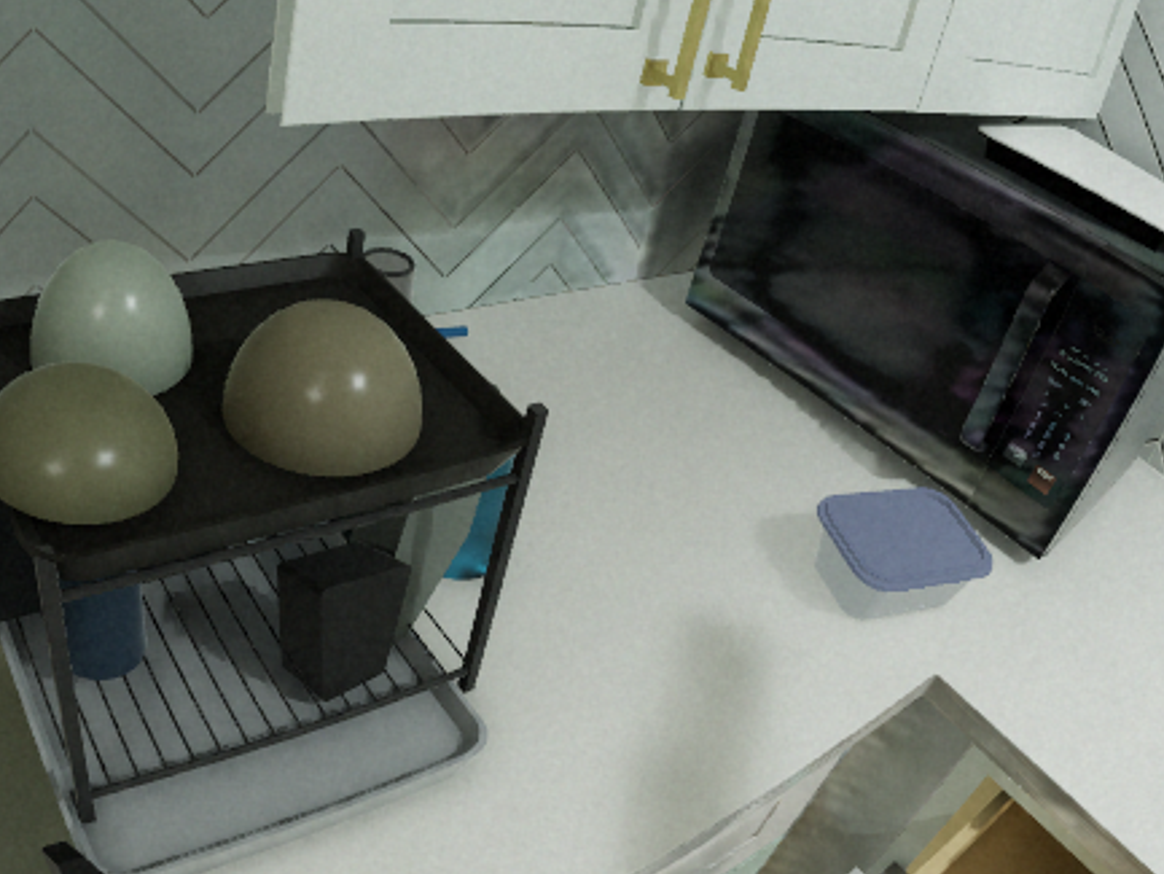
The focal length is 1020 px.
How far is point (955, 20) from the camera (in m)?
0.84
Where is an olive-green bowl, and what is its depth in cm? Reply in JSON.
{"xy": [90, 431], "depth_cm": 44.4}
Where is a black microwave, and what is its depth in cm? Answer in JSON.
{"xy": [974, 313], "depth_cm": 92.9}
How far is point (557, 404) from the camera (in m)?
1.04
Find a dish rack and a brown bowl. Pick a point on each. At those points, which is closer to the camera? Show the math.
Dish rack: pixel (151, 789), depth: about 56.2 cm
Brown bowl: pixel (326, 377), depth: about 50.8 cm
Compare the depths: 50.8 < 56.2
Closer: brown bowl
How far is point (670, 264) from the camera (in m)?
1.34
